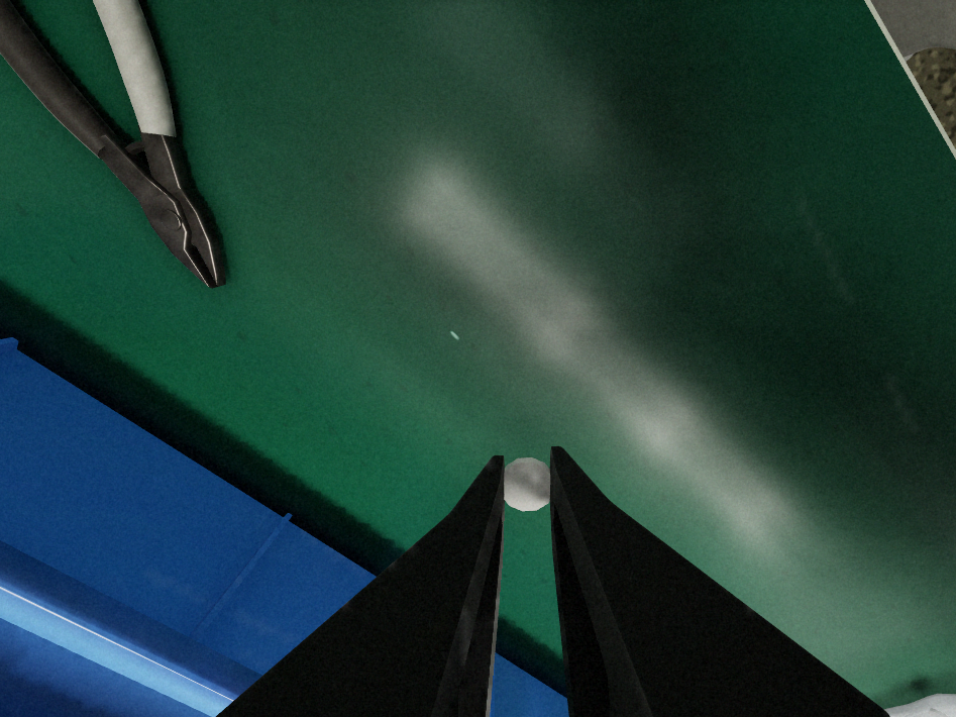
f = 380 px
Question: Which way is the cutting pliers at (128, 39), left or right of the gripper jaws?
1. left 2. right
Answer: 1

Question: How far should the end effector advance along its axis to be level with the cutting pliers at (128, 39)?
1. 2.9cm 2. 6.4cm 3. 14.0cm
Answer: 2

